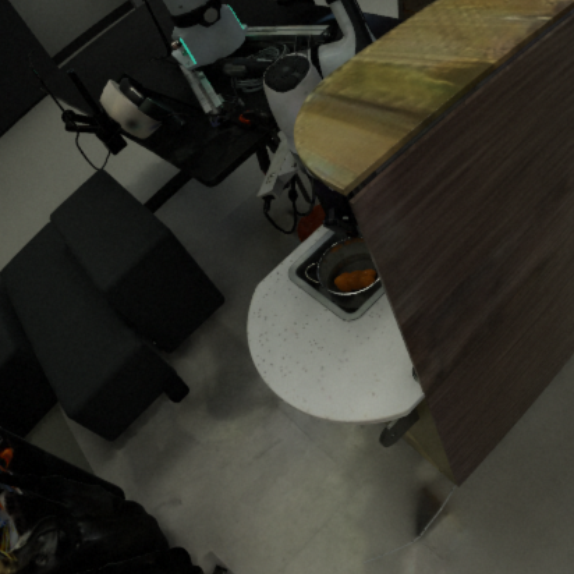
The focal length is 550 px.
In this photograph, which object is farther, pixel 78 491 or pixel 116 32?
pixel 116 32

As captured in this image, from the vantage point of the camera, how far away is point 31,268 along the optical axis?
197.8 cm

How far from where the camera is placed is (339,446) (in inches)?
54.41

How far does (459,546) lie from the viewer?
44.21 inches

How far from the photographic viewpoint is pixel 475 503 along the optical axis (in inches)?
45.96

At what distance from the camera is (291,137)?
79.4 cm

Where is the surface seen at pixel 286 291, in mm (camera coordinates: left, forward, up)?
(1, 990, -9)

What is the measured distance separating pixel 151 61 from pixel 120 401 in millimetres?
993

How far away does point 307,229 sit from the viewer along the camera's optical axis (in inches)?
72.33

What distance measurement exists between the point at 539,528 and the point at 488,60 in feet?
3.38

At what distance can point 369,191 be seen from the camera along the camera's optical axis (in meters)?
0.48

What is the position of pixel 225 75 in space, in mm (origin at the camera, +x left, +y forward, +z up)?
(143, 1186, 478)

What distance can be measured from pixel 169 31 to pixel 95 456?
1366mm

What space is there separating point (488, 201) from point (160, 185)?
193.6cm

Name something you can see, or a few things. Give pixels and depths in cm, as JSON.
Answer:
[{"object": "headset", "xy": [121, 95], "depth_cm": 108.4}, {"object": "bag", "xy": [52, 532], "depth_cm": 107.3}]

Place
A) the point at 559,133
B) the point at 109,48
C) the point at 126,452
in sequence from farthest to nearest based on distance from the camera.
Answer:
the point at 109,48 > the point at 126,452 > the point at 559,133

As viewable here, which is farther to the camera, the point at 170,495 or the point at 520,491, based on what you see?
the point at 170,495

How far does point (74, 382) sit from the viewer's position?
60.60 inches
